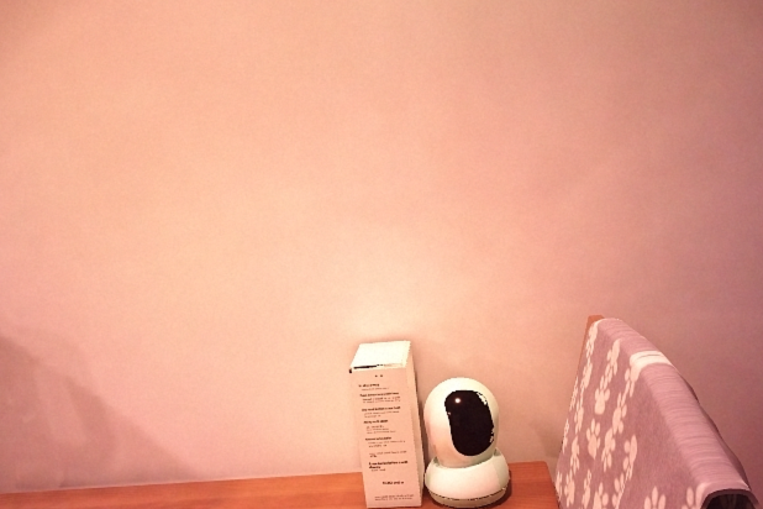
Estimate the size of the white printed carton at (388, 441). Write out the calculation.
True size ≈ 16.3 cm
Opposite edges: (378, 342), (396, 507)
Apparent size = √((396 − 378)² + (507 − 342)²) = 166 px
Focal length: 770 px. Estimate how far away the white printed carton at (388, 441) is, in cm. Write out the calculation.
Depth = focal length × true size ÷ apparent size = 770 × 16.3 ÷ 166 = 75.6 cm
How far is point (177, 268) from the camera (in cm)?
82.6
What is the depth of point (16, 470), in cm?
90.2
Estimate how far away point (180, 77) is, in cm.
78.3
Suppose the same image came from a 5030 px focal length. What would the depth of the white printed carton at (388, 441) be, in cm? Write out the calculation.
Depth = focal length × true size ÷ apparent size = 5030 × 16.3 ÷ 166 = 493.9 cm
